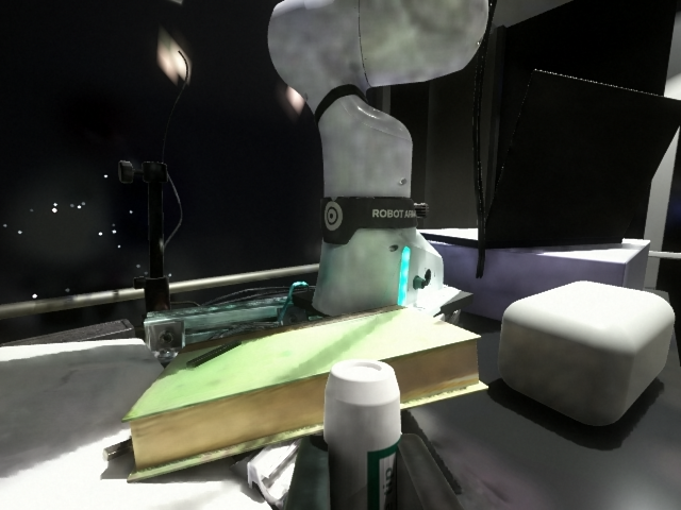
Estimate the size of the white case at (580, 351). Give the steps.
Actual span ≈ 16.9 cm
Endpoints: (500, 337), (663, 366)
Span in the image = √((663 − 500)² + (366 − 337)²) = 166 px
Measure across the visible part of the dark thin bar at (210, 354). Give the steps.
Actual span ≈ 4.9 cm
Endpoints: (186, 366), (241, 340)
Span in the image = √((241 − 186)² + (366 − 340)²) = 61 px
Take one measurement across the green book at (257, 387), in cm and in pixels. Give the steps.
Actual span ≈ 21.3 cm
Endpoints: (122, 422), (470, 332)
Span in the image = √((470 − 122)² + (422 − 332)²) = 359 px
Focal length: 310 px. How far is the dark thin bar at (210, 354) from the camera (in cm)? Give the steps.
Depth = focal length × actual span ÷ span in the image = 310 × 4.9 ÷ 61 = 24.9 cm
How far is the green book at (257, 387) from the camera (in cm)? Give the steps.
Depth = focal length × actual span ÷ span in the image = 310 × 21.3 ÷ 359 = 18.4 cm
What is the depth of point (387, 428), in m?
0.064
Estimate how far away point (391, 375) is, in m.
0.068
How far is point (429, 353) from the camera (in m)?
0.203
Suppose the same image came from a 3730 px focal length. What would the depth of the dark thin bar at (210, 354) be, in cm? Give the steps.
Depth = focal length × actual span ÷ span in the image = 3730 × 4.9 ÷ 61 = 299.6 cm
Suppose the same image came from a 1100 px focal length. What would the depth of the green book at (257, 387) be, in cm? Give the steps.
Depth = focal length × actual span ÷ span in the image = 1100 × 21.3 ÷ 359 = 65.3 cm
